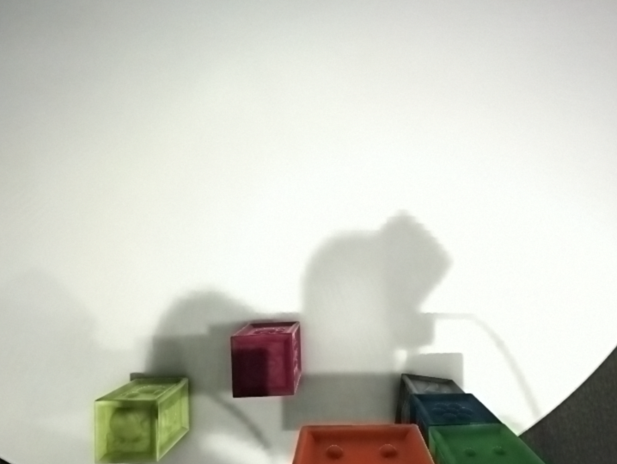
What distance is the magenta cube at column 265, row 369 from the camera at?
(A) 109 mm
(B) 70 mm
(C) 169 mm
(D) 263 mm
D

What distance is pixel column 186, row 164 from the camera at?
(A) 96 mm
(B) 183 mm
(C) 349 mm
C

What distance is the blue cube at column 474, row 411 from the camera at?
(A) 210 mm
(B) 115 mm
A

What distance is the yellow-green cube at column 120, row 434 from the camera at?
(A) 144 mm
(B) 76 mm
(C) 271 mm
C

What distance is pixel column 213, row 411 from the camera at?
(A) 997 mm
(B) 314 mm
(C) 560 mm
B

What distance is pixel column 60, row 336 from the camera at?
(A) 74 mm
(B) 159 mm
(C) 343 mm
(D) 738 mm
C

